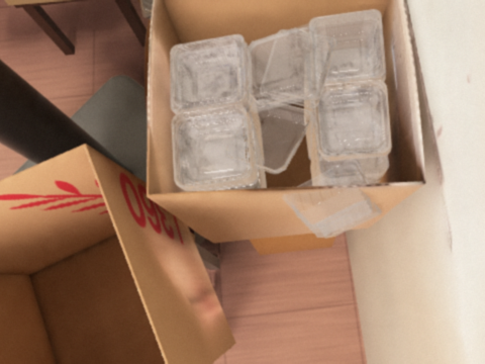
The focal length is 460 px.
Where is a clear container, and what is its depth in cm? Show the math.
Pixel: (271, 85)
Edge pixels: (280, 32), (286, 105)
Size in pixels = sqrt((286 - 280)^2 + (105 - 32)^2) = 73 px
Actual size: about 9.1 cm
Distance = focal length * actual size / size in pixels = 460 * 9.1 / 73 = 57.3 cm
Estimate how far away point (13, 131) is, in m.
0.894
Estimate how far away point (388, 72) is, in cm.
68.0
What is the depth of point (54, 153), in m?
1.024
